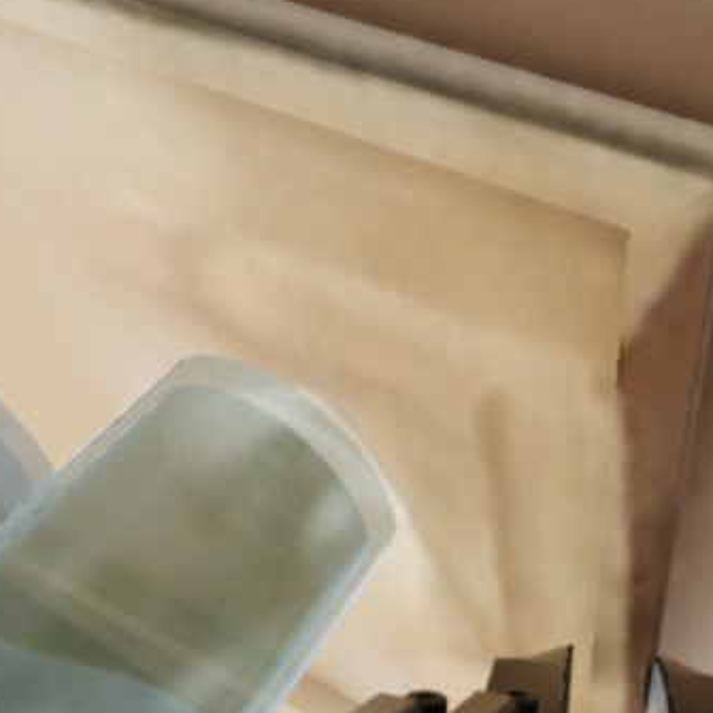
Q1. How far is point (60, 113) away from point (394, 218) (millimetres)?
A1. It's about 73 millimetres.

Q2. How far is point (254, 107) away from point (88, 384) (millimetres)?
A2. It's about 122 millimetres.

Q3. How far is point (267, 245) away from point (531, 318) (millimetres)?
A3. It's about 53 millimetres.

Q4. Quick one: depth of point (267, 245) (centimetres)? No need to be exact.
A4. About 21 centimetres from the camera.

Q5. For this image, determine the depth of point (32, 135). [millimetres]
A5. I'd say 227 millimetres.

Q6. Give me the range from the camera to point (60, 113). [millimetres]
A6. Looks like 217 millimetres.

